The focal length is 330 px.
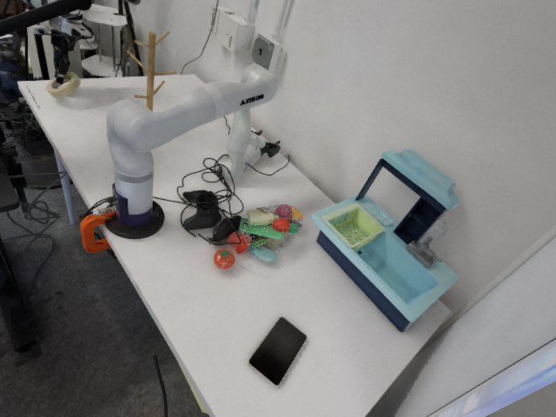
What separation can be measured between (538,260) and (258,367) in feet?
2.185

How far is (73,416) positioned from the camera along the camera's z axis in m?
1.165

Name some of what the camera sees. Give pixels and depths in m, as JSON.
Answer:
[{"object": "toy dish rack", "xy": [366, 228], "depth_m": 1.110}, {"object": "wooden holder", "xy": [153, 41], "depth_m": 1.049}, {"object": "smartphone", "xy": [285, 347], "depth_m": 0.791}, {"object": "black game controller", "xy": [207, 213], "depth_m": 0.964}]

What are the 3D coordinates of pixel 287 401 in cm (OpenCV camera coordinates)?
(1.9, 41.8, 71.6)

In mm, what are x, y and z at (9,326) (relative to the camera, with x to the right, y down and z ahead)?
(-1005, 440, 1222)

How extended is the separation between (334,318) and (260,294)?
0.215 metres

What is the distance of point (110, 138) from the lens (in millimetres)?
742

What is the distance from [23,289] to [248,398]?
126.0 centimetres

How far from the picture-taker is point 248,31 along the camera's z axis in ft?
4.422

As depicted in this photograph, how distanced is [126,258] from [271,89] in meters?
0.616

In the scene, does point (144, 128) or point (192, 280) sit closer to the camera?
point (144, 128)

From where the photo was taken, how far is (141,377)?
131.4cm

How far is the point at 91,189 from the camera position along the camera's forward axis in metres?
0.969

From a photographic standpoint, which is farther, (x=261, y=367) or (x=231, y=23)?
(x=231, y=23)

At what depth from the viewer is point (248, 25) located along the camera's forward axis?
1.330 m

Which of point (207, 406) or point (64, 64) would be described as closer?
point (207, 406)

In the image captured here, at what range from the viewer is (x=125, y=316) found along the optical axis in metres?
1.462

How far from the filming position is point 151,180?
836mm
